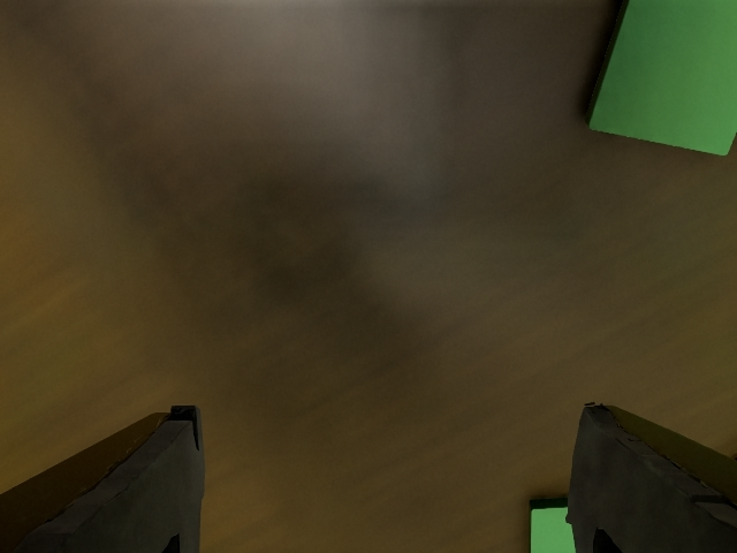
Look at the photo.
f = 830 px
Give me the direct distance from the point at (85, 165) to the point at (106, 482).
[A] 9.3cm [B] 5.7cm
[A] 9.3cm
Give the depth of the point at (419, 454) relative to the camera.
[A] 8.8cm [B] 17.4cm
[B] 17.4cm
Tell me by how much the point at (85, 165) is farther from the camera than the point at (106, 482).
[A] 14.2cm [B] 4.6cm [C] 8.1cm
[C] 8.1cm
